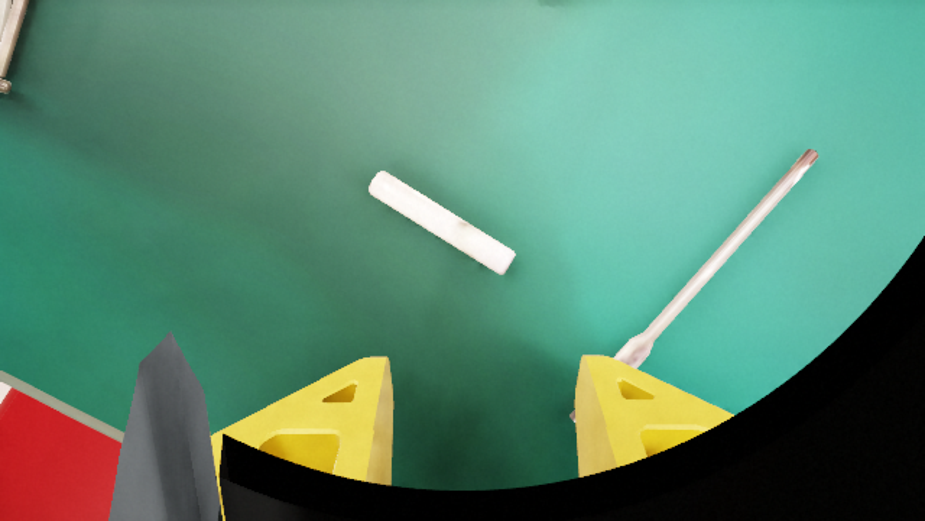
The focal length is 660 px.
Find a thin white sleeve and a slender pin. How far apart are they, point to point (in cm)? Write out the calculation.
Thin white sleeve: pixel (395, 193), depth ≈ 13.4 cm
Slender pin: pixel (649, 335), depth ≈ 13.6 cm
Difference across the image ≈ 6.0 cm
Depth difference = 13.6 - 13.4 = 0.2 cm
Distance = √(difference across the image² + depth difference²) = √(6.0² + 0.2²) = 6.0 cm
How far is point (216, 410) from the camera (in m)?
0.146
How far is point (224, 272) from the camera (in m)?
0.144
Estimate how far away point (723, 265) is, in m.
0.137
